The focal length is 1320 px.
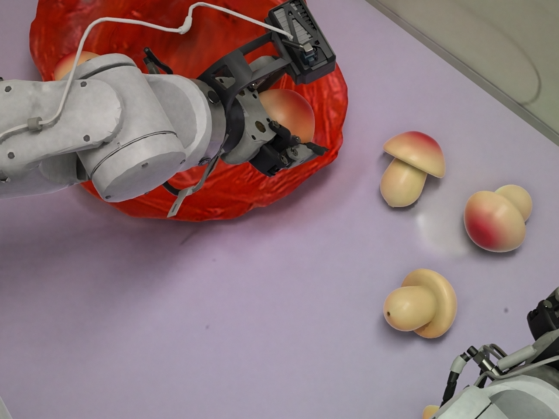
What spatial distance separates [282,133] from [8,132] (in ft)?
0.896

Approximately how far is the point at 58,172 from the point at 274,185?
279 mm

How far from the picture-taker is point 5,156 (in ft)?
3.316

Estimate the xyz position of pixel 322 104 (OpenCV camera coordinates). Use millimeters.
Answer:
(42, -103, 1309)

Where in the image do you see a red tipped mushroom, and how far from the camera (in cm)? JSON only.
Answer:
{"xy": [487, 213], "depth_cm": 128.0}

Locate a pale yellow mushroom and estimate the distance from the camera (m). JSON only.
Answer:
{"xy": [407, 303], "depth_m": 1.244}

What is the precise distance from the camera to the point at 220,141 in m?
1.107

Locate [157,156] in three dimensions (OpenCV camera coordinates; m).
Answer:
(-0.093, -0.041, 1.011)

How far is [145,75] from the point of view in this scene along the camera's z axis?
3.579ft

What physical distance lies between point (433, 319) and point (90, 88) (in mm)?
442

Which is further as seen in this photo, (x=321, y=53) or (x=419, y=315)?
(x=419, y=315)

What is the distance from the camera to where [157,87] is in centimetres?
109.8

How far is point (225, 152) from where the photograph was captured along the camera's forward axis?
115.4 cm

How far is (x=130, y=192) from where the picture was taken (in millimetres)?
1044

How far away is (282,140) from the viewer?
3.888ft

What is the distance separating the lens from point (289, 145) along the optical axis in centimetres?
119.4

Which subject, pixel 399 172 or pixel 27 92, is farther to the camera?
pixel 399 172

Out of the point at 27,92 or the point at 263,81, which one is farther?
the point at 263,81

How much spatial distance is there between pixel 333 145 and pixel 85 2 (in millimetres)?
298
